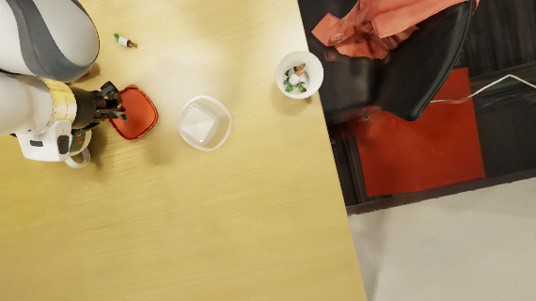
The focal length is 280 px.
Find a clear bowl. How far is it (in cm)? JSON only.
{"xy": [207, 121], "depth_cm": 59.1}
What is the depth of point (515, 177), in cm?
123.4
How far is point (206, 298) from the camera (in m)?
0.72
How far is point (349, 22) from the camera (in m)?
0.77
